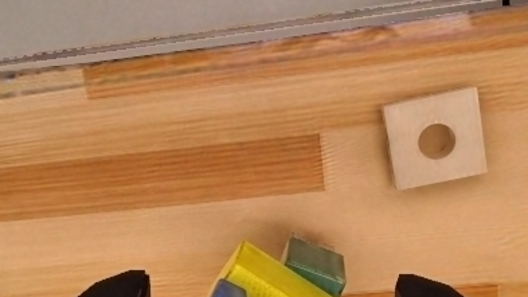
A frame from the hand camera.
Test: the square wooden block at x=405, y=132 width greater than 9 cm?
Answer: no
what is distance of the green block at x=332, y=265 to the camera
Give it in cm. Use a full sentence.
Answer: From the lens, the green block at x=332, y=265 is about 25.0 cm away.
